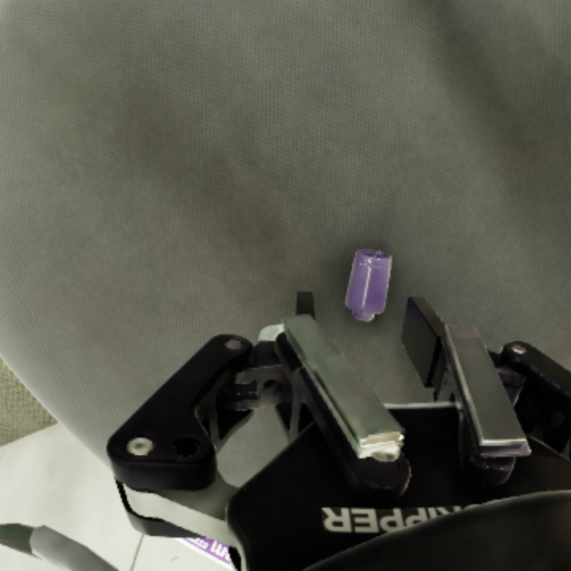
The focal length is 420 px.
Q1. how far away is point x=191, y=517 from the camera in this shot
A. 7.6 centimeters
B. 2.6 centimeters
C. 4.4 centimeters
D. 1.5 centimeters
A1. A

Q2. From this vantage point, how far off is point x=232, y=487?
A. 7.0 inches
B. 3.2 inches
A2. B

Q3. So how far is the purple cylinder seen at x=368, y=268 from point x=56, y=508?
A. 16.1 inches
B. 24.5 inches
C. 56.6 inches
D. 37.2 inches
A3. D

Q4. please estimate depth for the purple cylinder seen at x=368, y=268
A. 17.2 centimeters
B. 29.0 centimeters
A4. A

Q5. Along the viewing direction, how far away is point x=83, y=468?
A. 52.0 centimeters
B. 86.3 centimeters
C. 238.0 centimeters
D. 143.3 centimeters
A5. B

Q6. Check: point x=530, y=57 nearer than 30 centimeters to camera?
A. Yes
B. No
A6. A

